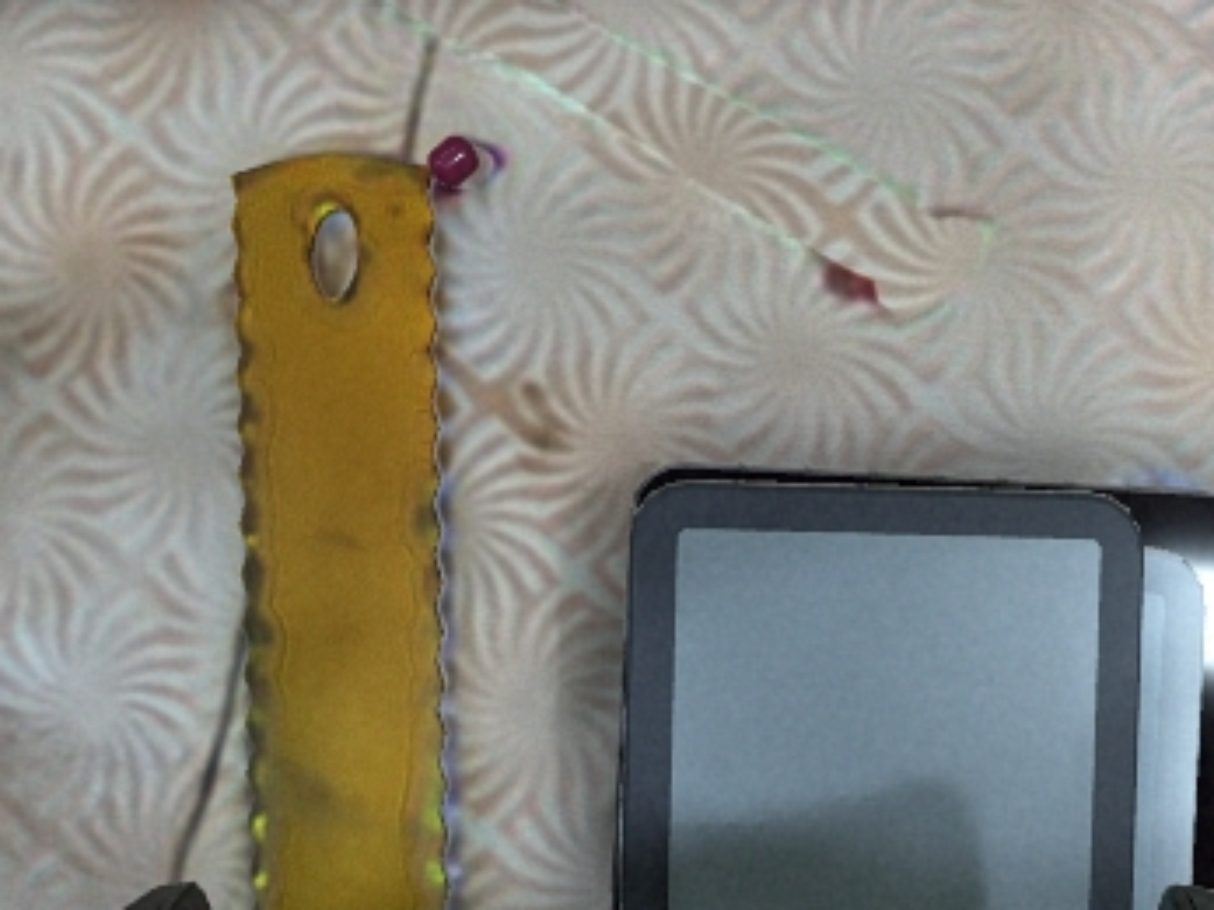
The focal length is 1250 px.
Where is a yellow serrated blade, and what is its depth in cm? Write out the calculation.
Pixel: (372, 488)
Opposite edges: (248, 710), (440, 705)
Apparent span = sqrt((440 - 248)^2 + (710 - 705)^2) = 192 px
Actual span ≈ 2.3 cm
Depth = focal length * actual span / apparent span = 1250 * 2.3 / 192 = 15.0 cm
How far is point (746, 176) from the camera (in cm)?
15.2
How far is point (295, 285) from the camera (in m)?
0.150
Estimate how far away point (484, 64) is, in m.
0.152
